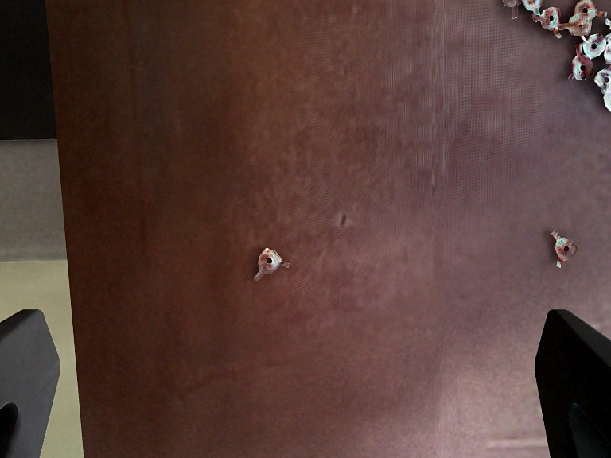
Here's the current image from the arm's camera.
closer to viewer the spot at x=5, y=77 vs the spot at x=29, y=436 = The spot at x=29, y=436.
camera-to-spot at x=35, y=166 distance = 68.0 centimeters.
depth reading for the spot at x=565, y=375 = 9.4 centimeters.
